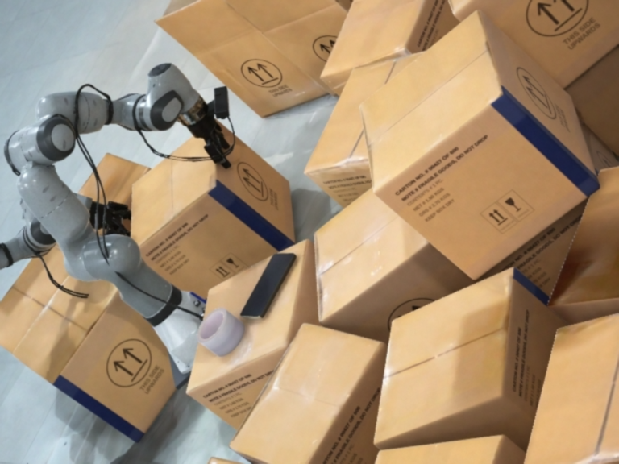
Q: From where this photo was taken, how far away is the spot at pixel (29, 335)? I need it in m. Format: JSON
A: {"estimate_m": 4.98}
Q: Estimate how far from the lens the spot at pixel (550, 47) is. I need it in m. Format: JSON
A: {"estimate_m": 3.75}
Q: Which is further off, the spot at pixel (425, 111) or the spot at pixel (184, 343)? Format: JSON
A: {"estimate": "spot at pixel (184, 343)"}
